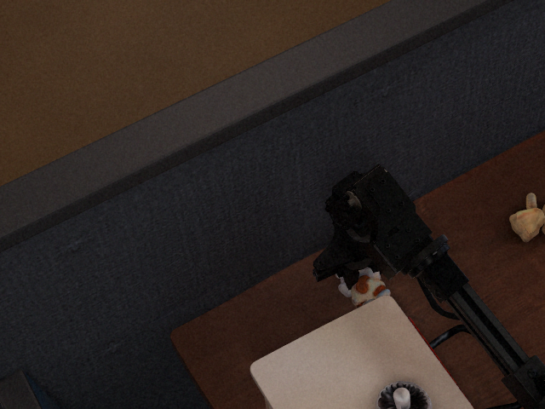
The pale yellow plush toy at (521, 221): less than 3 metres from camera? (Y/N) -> Y.
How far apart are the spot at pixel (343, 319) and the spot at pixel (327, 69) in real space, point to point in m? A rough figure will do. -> 0.2
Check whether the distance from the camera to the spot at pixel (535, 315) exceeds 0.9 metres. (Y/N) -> Y.
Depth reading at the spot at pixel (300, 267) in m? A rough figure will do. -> 1.2
